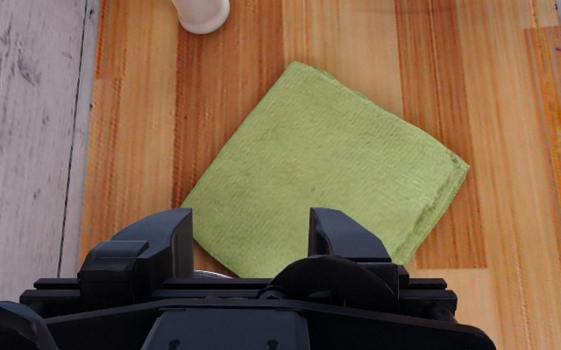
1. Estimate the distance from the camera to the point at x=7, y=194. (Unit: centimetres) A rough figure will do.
around 19 cm
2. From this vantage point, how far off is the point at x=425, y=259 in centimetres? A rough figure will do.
around 22 cm
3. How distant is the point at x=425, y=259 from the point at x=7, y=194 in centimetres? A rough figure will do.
around 19 cm
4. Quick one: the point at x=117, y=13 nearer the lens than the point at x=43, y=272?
no
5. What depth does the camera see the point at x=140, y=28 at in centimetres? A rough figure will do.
around 27 cm
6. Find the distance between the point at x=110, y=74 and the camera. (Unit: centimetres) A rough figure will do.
around 26 cm
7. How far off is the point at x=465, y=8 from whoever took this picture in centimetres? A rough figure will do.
around 24 cm
